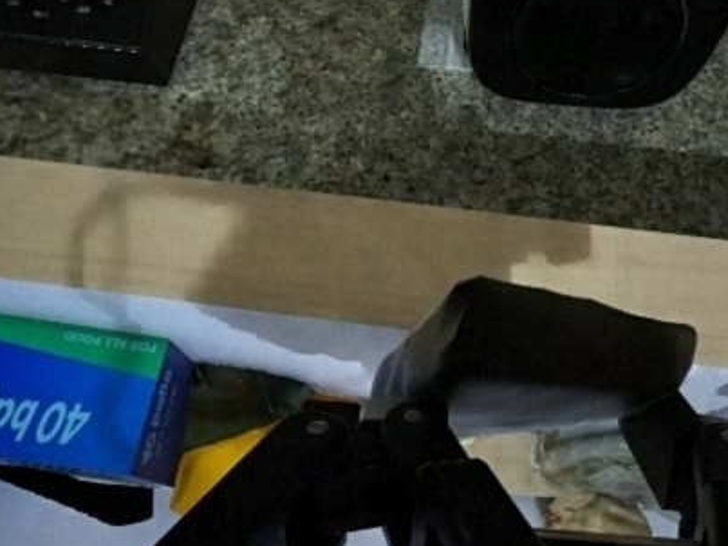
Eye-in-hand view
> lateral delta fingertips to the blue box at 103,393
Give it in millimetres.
217 left
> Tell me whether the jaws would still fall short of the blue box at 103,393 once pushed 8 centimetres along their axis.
yes
